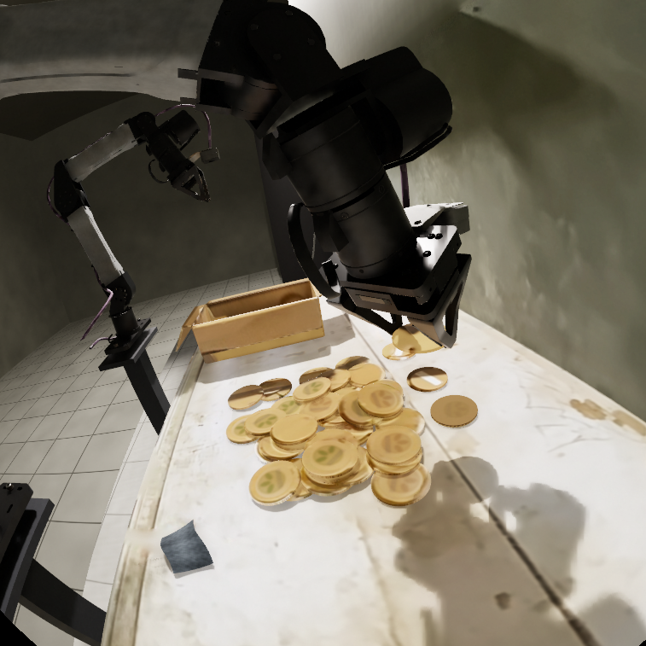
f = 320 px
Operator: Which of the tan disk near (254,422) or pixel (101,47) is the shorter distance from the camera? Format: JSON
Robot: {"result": "pixel (101,47)"}
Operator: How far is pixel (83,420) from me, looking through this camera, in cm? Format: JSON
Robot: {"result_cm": 144.7}
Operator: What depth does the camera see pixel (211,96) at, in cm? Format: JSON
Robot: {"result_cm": 15.5}
